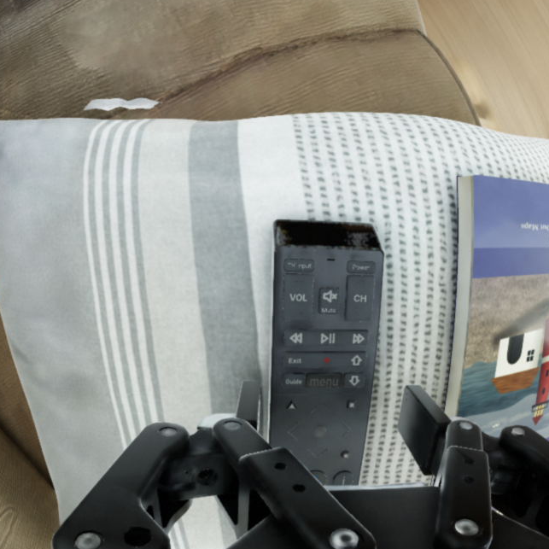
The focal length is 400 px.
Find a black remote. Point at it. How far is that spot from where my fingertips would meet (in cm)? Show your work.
Where the fingertips would meet: at (329, 400), depth ≈ 16.7 cm
Black remote: at (313, 383), depth ≈ 16.2 cm
Forward = object depth − fingertip depth = 16.2 − 16.7 = -0.5 cm
Right of the fingertips ≈ -0.8 cm
Down from the fingertips ≈ -0.8 cm
Straight-line distance = √(forward² + right² + down²) = √((-0.5)² + (-0.8)² + (-0.8)²) = 1.2 cm
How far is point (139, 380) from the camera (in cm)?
18.5
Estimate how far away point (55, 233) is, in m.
0.176
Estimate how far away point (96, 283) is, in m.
0.178
